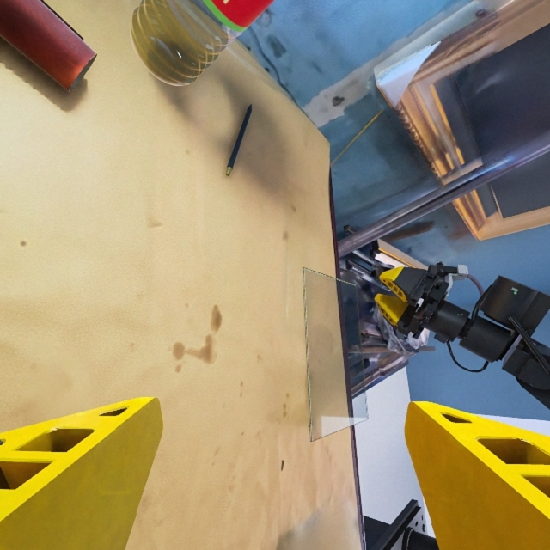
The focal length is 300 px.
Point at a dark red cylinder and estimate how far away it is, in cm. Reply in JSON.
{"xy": [33, 34], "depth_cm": 22.1}
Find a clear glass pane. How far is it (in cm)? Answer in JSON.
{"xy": [339, 312], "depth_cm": 55.1}
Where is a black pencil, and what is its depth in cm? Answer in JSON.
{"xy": [244, 120], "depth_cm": 43.4}
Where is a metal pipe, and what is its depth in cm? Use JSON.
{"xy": [368, 236], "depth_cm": 75.3}
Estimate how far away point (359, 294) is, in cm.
164.8
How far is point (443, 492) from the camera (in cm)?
7.1
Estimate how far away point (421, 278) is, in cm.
48.4
